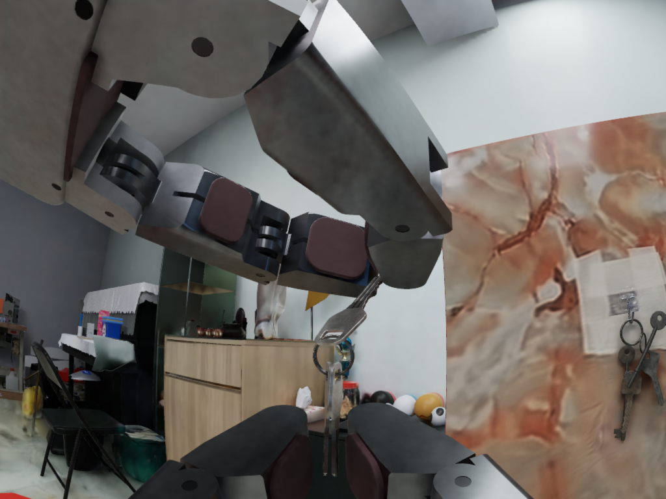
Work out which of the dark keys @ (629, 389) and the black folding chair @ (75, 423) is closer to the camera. the dark keys
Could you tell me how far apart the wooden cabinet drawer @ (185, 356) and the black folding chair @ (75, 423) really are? approximately 689 mm
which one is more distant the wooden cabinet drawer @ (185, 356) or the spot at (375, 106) the wooden cabinet drawer @ (185, 356)
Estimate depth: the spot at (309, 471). approximately 114 mm
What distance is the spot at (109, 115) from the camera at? approximately 110 mm
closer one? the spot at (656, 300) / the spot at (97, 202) the spot at (97, 202)
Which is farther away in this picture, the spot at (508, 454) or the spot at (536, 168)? the spot at (536, 168)
